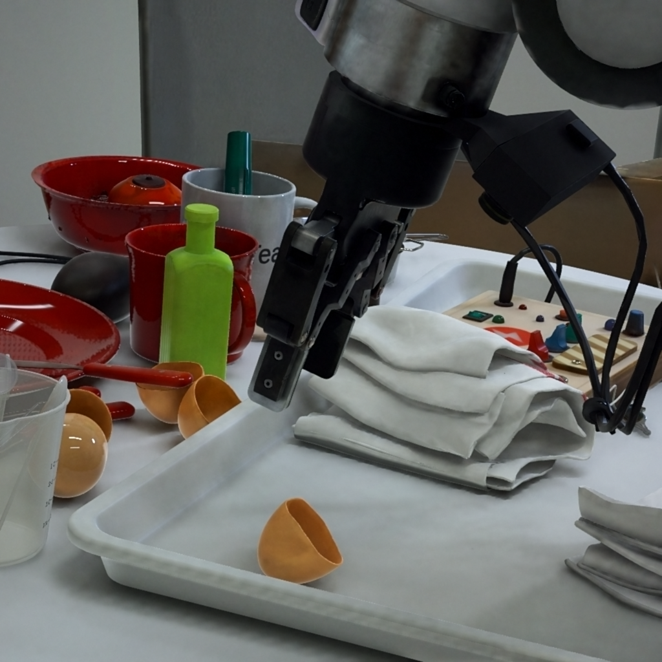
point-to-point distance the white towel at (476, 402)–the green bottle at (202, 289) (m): 0.2
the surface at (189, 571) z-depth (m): 1.0
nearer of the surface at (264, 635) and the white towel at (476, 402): surface at (264, 635)
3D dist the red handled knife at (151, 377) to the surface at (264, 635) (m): 0.3
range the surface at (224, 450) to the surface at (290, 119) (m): 1.0
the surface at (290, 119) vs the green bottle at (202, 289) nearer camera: green bottle at (202, 289)
